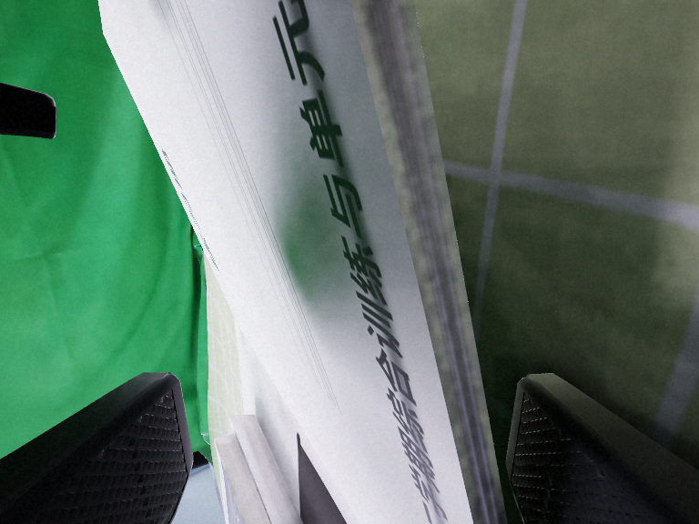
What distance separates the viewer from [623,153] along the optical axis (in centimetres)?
6.1

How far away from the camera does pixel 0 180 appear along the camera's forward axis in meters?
0.395

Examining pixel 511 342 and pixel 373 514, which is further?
pixel 373 514

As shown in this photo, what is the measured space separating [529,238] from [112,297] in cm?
49.4

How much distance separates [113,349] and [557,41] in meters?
0.542

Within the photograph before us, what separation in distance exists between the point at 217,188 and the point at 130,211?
39.2 cm

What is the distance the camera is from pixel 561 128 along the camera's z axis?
0.228 ft

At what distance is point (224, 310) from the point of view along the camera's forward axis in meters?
0.412

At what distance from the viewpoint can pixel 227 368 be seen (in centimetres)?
44.5

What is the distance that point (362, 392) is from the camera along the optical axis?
2.69 inches

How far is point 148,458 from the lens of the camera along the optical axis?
6.4 cm

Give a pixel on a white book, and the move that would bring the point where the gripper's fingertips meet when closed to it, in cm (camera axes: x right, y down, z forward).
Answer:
(279, 495), offset (-4.1, 11.2, 17.8)

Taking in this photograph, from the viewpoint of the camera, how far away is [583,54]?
0.064 metres

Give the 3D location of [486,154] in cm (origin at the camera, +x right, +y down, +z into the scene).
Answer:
(2.8, -2.2, 8.5)

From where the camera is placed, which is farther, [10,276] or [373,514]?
[10,276]

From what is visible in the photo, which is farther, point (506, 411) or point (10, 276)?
point (10, 276)

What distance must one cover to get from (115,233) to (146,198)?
0.049 meters

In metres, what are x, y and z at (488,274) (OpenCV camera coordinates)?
(0.030, 0.003, 0.089)
